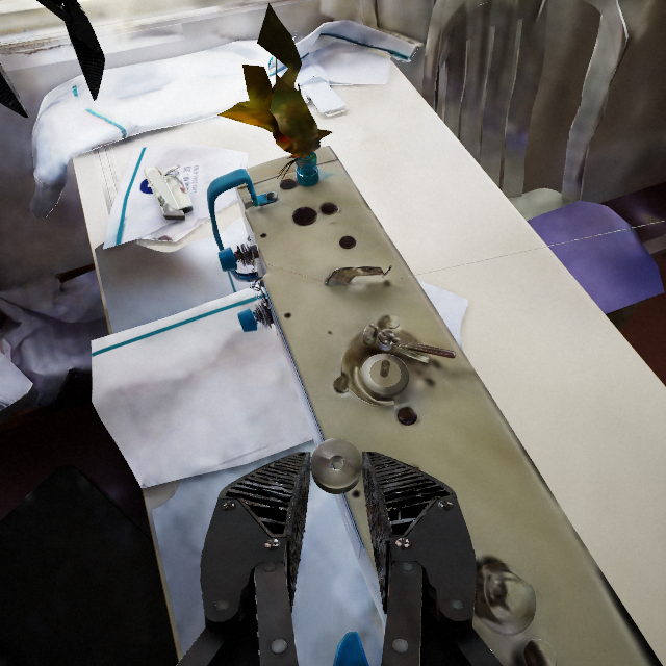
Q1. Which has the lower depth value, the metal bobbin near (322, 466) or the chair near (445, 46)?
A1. The metal bobbin

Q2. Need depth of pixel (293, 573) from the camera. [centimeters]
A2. Approximately 15.9 cm

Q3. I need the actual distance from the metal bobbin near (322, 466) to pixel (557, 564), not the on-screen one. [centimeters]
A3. Approximately 12.7 cm

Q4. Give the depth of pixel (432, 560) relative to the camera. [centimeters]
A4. Approximately 13.8 cm

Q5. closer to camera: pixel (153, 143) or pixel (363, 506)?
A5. Pixel (363, 506)

